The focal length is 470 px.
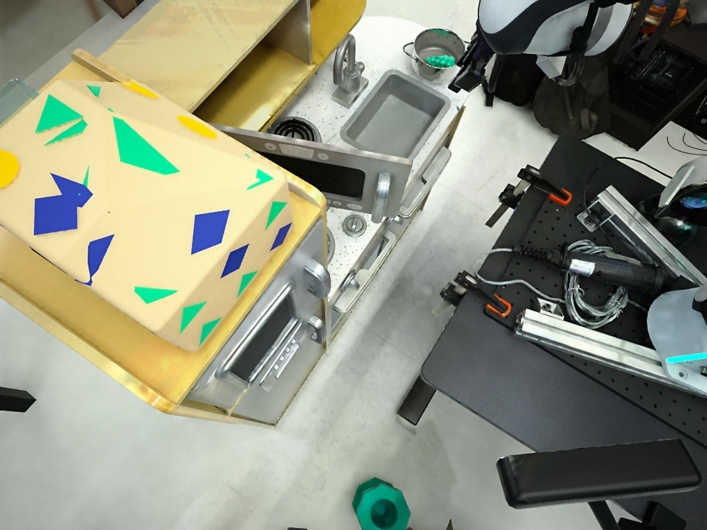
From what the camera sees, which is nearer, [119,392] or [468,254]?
[119,392]

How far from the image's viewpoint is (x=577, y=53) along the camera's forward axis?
0.548 m

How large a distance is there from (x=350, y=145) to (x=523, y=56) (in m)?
1.026

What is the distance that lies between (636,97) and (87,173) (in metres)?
1.881

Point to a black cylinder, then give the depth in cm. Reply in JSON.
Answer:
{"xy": [576, 261], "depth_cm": 81.1}

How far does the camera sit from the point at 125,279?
0.353 m

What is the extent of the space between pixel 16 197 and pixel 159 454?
1.233m

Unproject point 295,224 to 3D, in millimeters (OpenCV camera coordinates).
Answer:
(-67, -46, 537)

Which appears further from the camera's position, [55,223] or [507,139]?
[507,139]

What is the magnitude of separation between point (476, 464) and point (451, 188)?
0.936 m

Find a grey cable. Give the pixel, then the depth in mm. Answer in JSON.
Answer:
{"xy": [573, 289], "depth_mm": 821}

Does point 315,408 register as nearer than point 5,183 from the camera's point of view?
No

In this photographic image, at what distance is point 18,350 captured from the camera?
1.445 metres

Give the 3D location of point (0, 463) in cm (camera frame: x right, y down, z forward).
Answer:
(-100.6, 56.5, 133.5)

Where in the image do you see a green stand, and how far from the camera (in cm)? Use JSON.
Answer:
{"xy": [378, 495], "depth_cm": 116.5}

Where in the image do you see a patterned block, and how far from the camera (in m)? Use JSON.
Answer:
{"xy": [121, 230], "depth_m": 0.347}

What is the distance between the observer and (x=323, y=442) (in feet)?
4.592

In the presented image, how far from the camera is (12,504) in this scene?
4.270ft

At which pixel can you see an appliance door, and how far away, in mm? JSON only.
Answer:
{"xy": [246, 360], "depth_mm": 618}

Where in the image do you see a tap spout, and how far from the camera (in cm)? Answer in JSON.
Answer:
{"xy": [350, 38], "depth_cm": 96.4}

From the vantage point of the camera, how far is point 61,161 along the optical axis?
34.9 centimetres

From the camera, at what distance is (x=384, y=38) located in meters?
1.218

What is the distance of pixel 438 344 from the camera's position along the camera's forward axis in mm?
804
